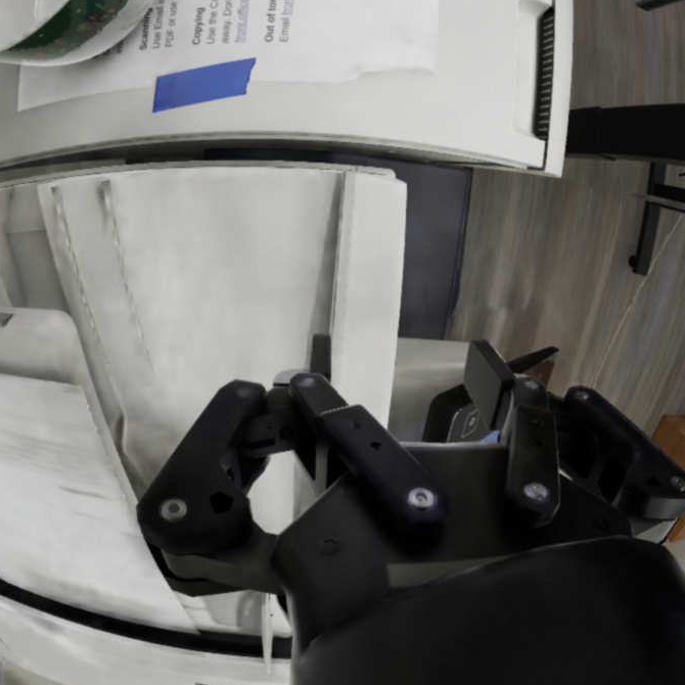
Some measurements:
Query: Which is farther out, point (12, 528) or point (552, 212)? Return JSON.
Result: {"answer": "point (552, 212)"}
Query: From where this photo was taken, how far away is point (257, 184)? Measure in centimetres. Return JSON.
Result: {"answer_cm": 19.2}
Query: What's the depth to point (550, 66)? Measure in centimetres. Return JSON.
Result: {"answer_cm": 20.5}
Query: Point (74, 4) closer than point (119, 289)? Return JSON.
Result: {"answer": true}
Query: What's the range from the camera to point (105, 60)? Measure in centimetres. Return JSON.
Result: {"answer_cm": 18.1}
